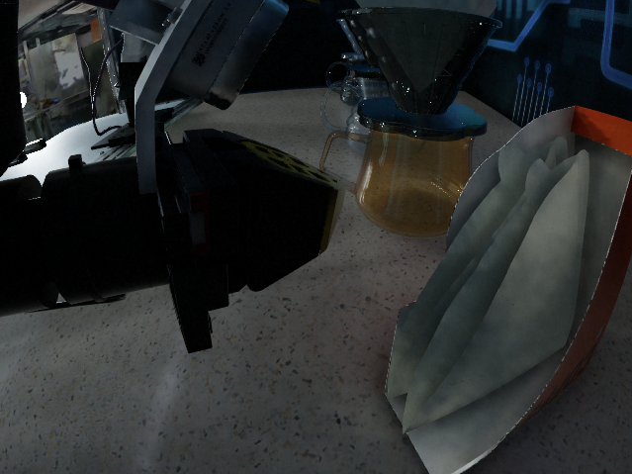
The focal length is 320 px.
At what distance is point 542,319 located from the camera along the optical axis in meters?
0.117

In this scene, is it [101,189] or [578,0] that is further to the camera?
[578,0]

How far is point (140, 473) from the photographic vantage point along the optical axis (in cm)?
10.9

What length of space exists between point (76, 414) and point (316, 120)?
0.511 m

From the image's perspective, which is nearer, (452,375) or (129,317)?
(452,375)

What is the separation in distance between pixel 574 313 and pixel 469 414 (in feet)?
0.284

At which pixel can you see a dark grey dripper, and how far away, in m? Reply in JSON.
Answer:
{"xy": [425, 52], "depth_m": 0.154}

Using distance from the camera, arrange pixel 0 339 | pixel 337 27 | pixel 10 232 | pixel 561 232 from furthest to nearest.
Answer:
pixel 337 27 → pixel 0 339 → pixel 561 232 → pixel 10 232

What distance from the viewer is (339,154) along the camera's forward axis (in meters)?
0.385

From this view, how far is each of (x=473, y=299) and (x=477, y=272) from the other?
0.038ft

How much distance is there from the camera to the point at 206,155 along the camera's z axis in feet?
0.344

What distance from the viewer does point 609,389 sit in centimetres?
11.5

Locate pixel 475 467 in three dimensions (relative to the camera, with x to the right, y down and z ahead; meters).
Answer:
(0.073, 0.106, 0.106)

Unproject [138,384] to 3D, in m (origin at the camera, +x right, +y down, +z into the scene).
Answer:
(-0.103, 0.085, 0.151)

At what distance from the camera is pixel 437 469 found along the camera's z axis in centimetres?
10.7

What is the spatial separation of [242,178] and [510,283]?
0.105m

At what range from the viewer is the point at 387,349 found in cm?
16.6

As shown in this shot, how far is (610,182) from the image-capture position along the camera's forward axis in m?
0.106
